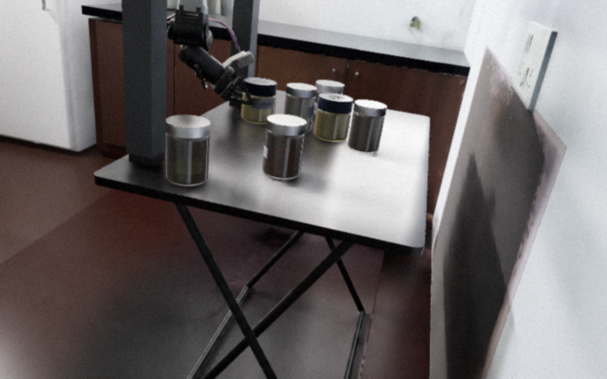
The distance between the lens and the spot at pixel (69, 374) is 5 feet.
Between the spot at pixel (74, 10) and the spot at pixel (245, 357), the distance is 7 feet.
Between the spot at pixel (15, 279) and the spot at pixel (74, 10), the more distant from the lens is the spot at pixel (74, 10).
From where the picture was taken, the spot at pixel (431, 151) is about 8 feet away.
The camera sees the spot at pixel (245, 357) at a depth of 5 feet.
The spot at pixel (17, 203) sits 7 feet from the camera.
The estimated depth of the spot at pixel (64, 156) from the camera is 9 feet.
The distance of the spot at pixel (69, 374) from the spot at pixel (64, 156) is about 6 feet.
